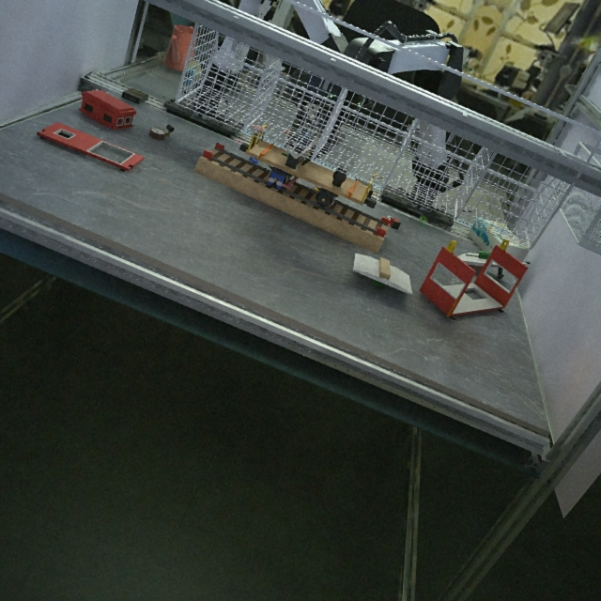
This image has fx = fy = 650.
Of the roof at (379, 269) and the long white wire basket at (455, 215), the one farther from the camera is the roof.
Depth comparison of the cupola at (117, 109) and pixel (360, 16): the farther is pixel (360, 16).
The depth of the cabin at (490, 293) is 1.38 metres.
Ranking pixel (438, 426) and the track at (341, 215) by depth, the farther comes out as the track at (341, 215).
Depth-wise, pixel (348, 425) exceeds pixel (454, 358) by 0.98 metres.
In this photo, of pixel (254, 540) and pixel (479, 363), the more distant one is pixel (254, 540).
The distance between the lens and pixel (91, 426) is 1.72 metres.
